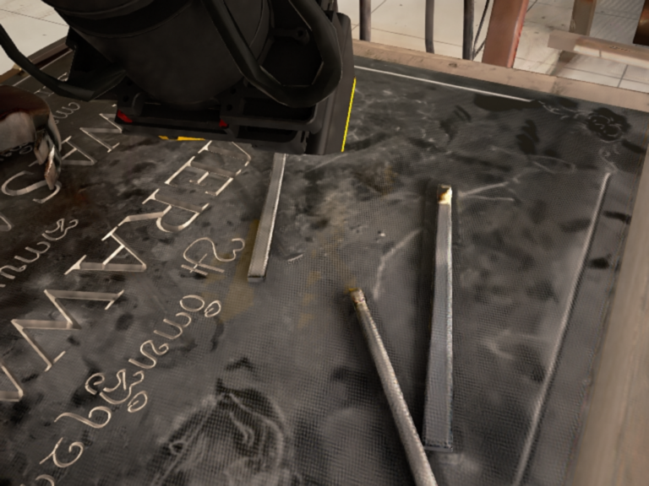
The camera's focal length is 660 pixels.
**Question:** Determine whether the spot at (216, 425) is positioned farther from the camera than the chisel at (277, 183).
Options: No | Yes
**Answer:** No

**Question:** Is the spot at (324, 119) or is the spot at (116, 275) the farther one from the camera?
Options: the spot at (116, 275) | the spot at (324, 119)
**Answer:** the spot at (116, 275)

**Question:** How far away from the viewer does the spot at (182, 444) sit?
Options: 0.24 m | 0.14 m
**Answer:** 0.24 m

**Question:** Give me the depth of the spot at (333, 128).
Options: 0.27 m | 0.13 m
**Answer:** 0.27 m

